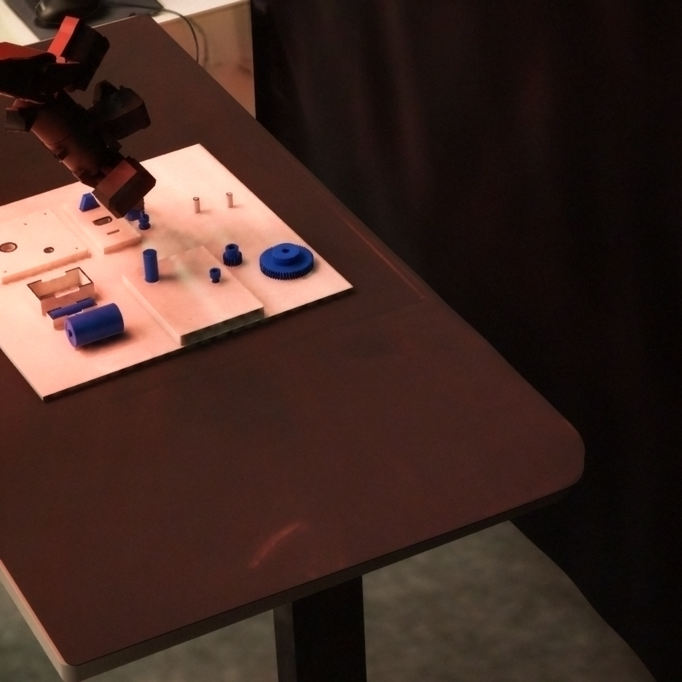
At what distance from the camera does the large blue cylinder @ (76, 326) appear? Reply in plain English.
In this image, the depth of the large blue cylinder @ (76, 326) is roughly 2.53 metres.
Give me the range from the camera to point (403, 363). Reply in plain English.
Along the camera's viewing axis, point (403, 363) is 2.52 metres out.
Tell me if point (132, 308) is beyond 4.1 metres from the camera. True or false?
false
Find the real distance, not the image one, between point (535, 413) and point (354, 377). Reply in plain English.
The real-world distance between point (535, 413) and point (354, 377) is approximately 0.20 metres.
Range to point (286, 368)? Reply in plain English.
Along the camera's viewing axis, point (286, 368) is 2.52 metres out.
